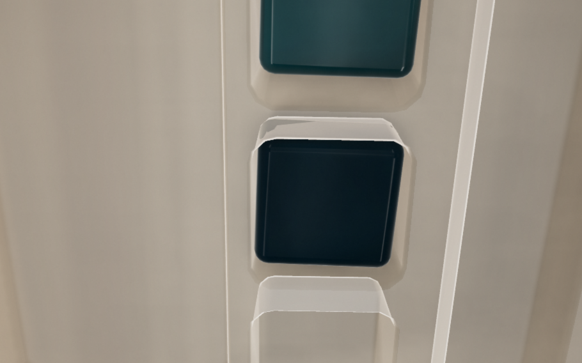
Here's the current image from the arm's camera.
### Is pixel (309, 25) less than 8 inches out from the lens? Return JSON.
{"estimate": true}

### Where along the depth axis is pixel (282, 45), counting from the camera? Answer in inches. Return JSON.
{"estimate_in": 3.7}

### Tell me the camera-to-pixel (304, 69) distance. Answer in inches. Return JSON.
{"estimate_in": 3.8}

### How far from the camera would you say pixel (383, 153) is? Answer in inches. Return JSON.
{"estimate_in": 4.0}

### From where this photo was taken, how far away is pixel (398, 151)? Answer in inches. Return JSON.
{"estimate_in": 4.0}

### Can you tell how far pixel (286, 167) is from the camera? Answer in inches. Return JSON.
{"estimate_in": 4.0}

